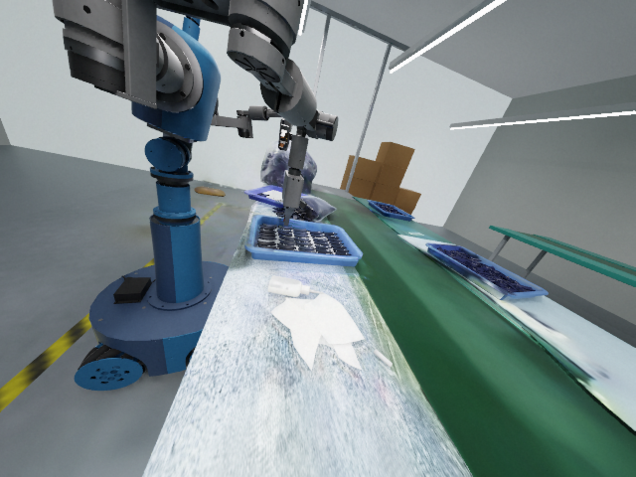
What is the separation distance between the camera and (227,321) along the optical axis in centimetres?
32.1

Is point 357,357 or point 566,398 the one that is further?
point 566,398

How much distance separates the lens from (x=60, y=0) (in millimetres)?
224

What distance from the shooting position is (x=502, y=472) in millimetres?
233

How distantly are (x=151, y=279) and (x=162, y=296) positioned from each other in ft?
0.625

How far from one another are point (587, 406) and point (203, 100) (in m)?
1.102

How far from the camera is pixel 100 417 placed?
667 millimetres

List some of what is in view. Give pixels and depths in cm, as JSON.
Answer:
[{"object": "white plastic bottle", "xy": [283, 287], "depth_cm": 39.7}, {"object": "blue parts tray", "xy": [262, 256], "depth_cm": 50.2}, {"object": "white wipe", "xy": [344, 330], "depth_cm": 35.0}]

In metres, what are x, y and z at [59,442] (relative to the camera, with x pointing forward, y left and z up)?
(0.601, 0.828, -0.653)

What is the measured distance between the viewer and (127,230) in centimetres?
170.3

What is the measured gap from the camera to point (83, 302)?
102.1 centimetres

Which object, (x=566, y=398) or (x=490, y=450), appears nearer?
(x=490, y=450)

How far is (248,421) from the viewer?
215 mm

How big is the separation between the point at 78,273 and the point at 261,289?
158.1cm

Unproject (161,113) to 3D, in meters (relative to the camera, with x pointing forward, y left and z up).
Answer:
(0.502, 0.418, 0.333)

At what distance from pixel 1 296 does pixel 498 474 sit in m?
1.962

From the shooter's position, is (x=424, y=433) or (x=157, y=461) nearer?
(x=157, y=461)

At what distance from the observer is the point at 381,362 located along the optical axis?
32.0cm
